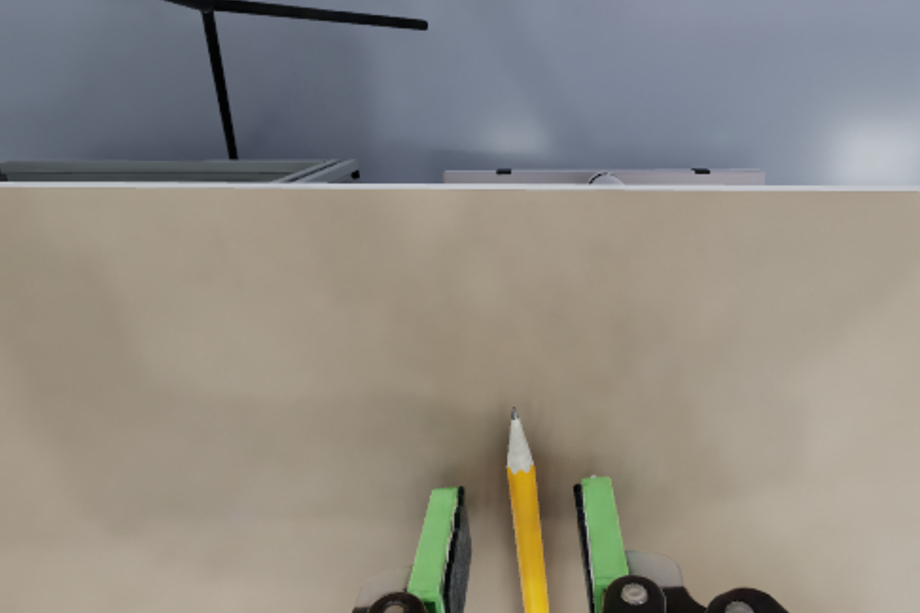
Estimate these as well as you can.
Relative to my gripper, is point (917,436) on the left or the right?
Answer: I'm going with right.
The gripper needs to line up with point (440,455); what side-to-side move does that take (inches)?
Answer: 0.9 inches left, more or less.
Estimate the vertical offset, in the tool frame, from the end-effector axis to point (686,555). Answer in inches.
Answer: It's 0.9 inches down.
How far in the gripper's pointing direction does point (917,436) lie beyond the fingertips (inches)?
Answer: Roughly 0.3 inches.
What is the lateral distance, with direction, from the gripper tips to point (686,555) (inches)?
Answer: Something like 1.9 inches right.
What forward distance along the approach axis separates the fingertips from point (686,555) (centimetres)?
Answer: Estimated 0.8 centimetres.
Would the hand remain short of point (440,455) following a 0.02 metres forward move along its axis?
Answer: No
